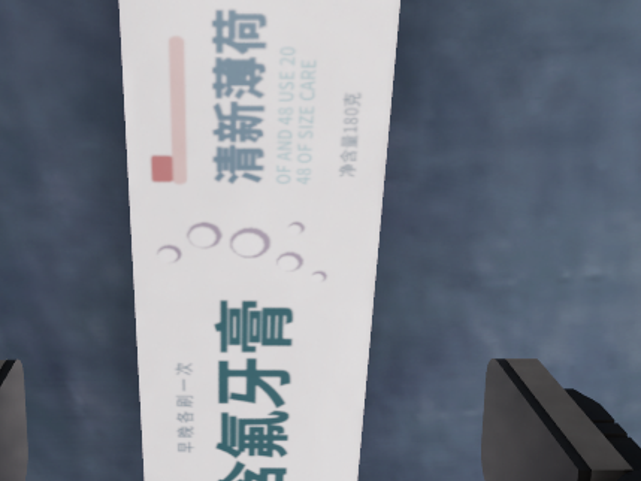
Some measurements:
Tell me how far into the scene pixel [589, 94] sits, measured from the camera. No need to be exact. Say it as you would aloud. twenty-four centimetres
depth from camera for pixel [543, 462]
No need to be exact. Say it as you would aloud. twelve centimetres
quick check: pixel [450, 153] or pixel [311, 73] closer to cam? pixel [311, 73]
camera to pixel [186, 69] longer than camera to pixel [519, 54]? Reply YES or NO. NO
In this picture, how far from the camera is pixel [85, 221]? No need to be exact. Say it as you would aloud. twenty-five centimetres
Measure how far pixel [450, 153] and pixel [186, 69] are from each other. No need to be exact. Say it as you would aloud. nine centimetres
